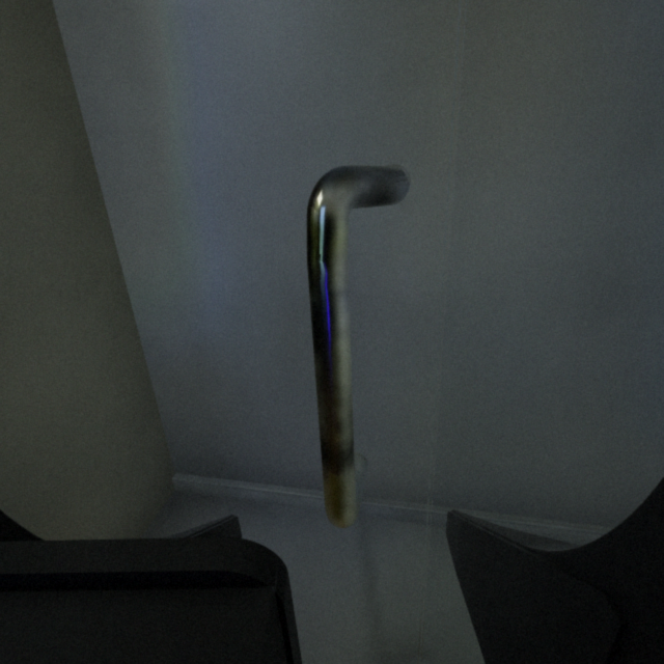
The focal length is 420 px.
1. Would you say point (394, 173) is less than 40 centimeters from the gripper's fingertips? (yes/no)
yes
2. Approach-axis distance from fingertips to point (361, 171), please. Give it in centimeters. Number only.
9.3
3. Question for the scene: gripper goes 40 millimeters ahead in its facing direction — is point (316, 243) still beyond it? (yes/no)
yes
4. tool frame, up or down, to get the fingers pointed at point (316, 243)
up
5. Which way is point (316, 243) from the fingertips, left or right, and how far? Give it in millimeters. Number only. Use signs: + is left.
12
